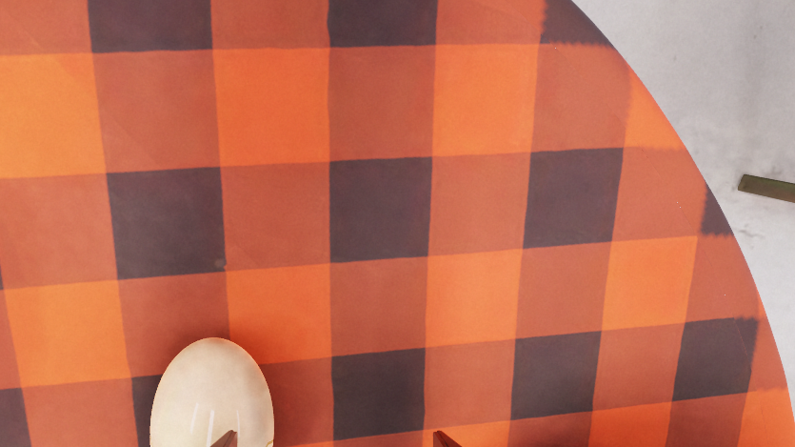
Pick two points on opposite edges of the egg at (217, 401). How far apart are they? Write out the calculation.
Actual size: about 4.1 cm
Edges: (154, 401), (272, 402)
Size in the image = sqrt((272 - 154)^2 + (402 - 401)^2) = 118 px
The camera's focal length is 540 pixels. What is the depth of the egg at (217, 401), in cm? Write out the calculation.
Depth = focal length * actual size / size in the image = 540 * 4.1 / 118 = 18.8 cm
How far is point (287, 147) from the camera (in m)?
0.20
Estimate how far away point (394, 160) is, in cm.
20.8
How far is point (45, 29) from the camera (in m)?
0.18
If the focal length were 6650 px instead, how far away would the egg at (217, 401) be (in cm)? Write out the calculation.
Depth = focal length * actual size / size in the image = 6650 * 4.1 / 118 = 231.1 cm
